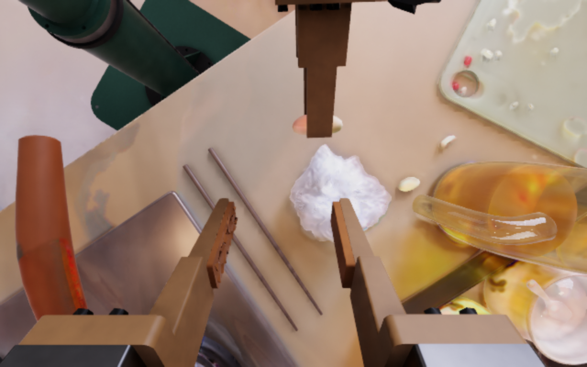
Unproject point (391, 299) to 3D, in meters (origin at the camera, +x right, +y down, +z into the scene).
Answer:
(0.026, 0.030, 0.068)

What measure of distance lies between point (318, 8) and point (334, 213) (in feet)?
0.249

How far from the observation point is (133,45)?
0.518 meters

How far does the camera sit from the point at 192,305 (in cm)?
7.1

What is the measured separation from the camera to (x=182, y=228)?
0.307m

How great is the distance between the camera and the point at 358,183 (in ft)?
0.884

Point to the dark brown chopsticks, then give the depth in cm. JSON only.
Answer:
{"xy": [233, 184], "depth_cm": 30.3}

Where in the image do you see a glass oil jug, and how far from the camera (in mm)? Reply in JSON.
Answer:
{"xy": [536, 200], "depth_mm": 184}

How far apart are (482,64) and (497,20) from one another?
0.168 ft

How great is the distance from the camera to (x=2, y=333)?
31.3cm

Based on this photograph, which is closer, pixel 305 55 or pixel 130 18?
pixel 305 55

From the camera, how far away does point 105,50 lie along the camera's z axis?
48.8cm

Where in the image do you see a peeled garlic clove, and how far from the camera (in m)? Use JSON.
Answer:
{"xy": [408, 184], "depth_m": 0.297}

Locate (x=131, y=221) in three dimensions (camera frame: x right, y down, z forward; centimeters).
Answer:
(-19.2, 4.5, 30.6)

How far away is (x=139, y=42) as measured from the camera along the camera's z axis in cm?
52.9

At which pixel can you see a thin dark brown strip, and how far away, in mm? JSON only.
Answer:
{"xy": [248, 258], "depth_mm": 308}

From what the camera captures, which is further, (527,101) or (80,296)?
(527,101)

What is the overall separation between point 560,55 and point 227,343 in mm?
516

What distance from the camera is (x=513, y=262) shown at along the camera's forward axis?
25.8 centimetres

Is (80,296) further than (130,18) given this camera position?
No

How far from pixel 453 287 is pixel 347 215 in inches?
9.29
